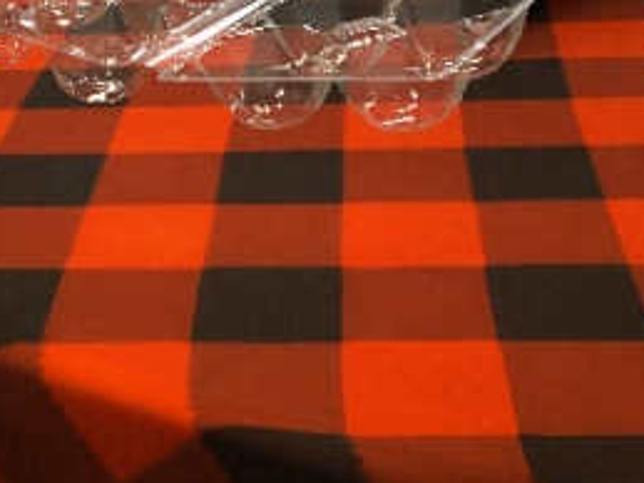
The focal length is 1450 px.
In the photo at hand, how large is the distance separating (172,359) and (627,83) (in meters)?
0.230

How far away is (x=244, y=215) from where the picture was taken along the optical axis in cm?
44.3

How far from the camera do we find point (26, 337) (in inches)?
15.09

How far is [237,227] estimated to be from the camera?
436mm

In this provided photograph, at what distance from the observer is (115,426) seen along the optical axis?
366 millimetres

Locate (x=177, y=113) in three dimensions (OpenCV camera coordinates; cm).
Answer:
(-5.2, -4.6, 51.7)

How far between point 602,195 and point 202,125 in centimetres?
14.3

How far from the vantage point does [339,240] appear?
0.426 m

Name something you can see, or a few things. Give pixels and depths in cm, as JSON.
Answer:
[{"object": "clear plastic egg carton", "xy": [150, 11], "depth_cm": 53.6}]

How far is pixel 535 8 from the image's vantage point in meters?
0.602

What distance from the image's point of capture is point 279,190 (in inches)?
18.01

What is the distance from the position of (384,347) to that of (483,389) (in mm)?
31

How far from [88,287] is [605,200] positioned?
0.158m

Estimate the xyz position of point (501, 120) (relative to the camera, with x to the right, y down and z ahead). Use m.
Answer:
(0.061, -0.041, 0.500)

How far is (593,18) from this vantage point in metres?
0.588
